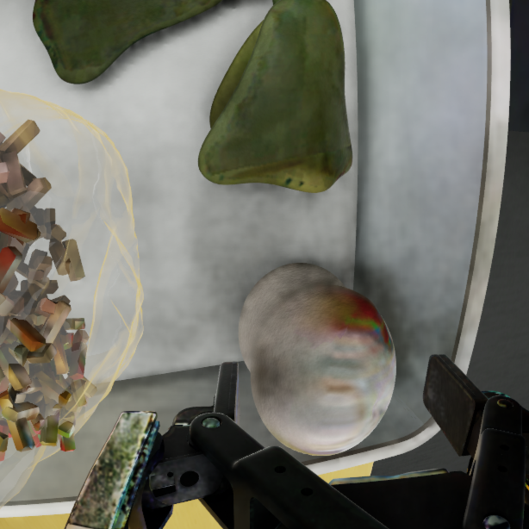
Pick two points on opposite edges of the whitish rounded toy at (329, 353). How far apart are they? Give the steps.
Physical span ≈ 5.8 cm
Opposite edges: (250, 375), (391, 337)
Apparent span = √((391 - 250)² + (375 - 337)²) = 146 px
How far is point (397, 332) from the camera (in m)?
0.215
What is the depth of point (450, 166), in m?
0.148
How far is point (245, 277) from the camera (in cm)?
22.3
